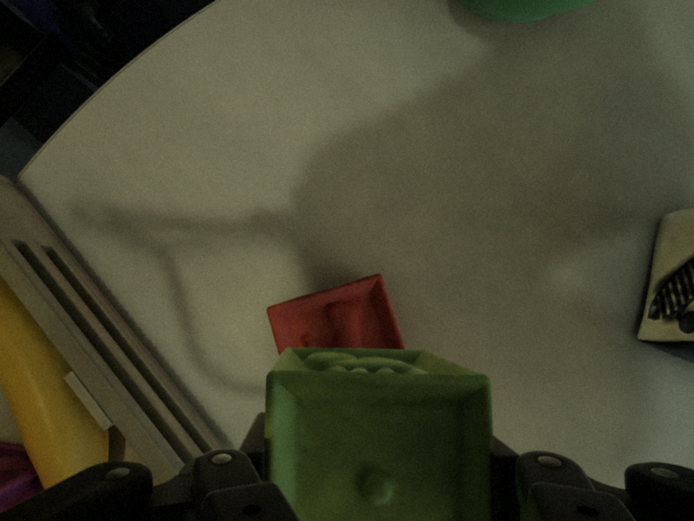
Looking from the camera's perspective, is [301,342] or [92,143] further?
[92,143]

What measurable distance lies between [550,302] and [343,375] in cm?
18.7

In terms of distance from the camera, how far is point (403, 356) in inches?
5.64

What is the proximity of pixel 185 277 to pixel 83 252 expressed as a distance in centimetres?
6.5

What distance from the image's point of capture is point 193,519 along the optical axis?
7.1 centimetres

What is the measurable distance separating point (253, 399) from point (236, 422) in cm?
1.6

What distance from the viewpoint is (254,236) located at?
234mm

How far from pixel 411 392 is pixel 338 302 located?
8.6 centimetres

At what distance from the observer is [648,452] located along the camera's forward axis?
23.1 cm

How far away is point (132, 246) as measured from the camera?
0.753 feet

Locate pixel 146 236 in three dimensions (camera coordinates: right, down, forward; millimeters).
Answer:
(-122, -15, 231)

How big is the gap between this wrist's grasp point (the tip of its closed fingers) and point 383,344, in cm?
5.7

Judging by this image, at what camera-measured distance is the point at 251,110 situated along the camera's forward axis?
244mm

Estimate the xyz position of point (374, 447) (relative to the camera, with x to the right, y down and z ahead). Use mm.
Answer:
(6, 45, 96)

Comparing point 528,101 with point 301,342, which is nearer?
point 301,342

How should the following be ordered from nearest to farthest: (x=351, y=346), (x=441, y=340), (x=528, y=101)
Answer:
(x=351, y=346) → (x=441, y=340) → (x=528, y=101)

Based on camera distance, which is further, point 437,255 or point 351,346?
point 437,255

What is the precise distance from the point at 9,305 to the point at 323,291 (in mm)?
158

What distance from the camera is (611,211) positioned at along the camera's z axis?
24.7cm

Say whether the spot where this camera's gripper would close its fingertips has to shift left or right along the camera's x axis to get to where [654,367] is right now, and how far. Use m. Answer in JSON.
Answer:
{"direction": "right", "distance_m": 0.169}

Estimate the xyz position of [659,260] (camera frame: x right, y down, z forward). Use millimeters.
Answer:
(174, 0, 234)

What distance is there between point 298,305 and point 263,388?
7.6 cm

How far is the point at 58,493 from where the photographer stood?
63 millimetres

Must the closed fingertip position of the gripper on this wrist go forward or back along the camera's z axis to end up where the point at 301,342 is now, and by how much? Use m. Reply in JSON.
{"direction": "forward", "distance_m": 0.050}

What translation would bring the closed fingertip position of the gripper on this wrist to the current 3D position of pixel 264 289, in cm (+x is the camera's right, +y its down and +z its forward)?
(-5.4, -4.2, 10.4)

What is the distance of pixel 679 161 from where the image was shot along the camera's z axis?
253mm

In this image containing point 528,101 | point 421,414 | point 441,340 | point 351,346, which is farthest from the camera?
point 528,101
